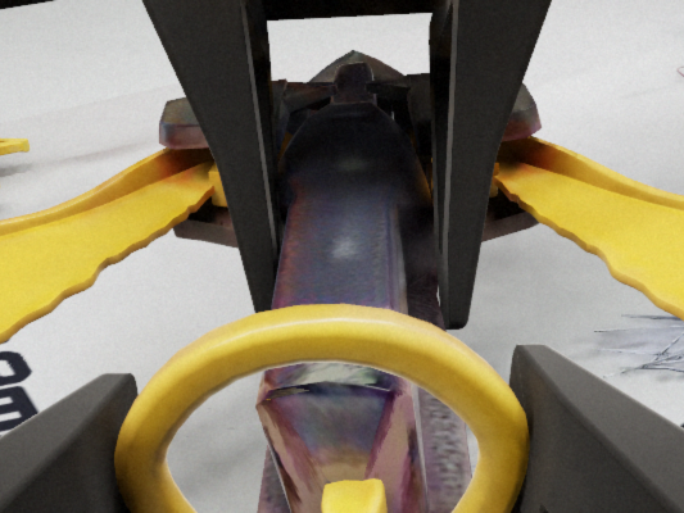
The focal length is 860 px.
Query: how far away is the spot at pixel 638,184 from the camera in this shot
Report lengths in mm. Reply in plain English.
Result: From the lens, the spot at pixel 638,184 is about 199 millimetres away.
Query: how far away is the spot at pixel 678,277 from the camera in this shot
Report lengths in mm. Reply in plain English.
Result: From the lens, the spot at pixel 678,277 is about 168 millimetres away.
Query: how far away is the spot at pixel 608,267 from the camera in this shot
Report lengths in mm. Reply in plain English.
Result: From the lens, the spot at pixel 608,267 is about 174 millimetres away.
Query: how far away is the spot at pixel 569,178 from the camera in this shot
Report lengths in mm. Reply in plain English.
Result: From the lens, the spot at pixel 569,178 is about 212 millimetres away.
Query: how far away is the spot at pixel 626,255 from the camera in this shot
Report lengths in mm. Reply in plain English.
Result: From the lens, the spot at pixel 626,255 is about 176 millimetres away.
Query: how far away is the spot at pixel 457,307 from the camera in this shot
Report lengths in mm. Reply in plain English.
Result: From the lens, the spot at pixel 457,307 is about 160 millimetres away.
